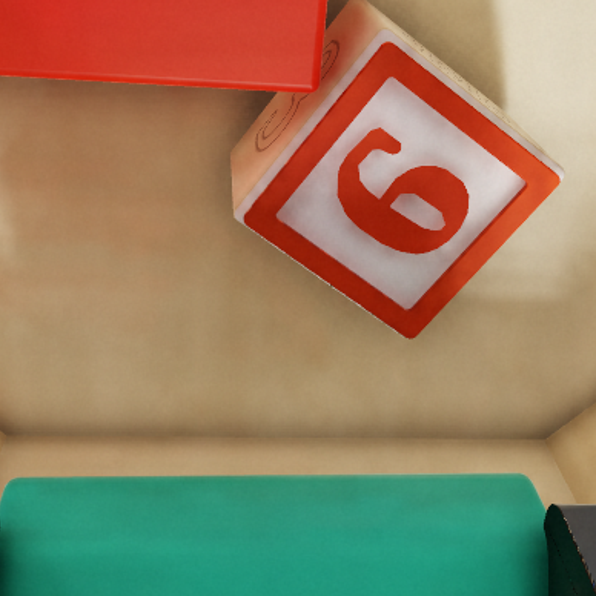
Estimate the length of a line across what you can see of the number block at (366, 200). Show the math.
Physical span ≈ 3.0 cm
Edge pixels: (310, 270), (464, 80)
Span in the image = sqrt((464 - 310)^2 + (270 - 80)^2) = 245 px
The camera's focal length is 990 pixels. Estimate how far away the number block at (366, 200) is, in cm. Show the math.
Distance = focal length * physical span / span in the image = 990 * 3.0 / 245 = 12.1 cm
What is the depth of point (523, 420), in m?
0.174
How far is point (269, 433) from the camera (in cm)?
17.5
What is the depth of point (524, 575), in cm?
10.2
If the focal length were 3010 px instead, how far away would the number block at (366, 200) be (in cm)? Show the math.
Distance = focal length * physical span / span in the image = 3010 * 3.0 / 245 = 36.9 cm
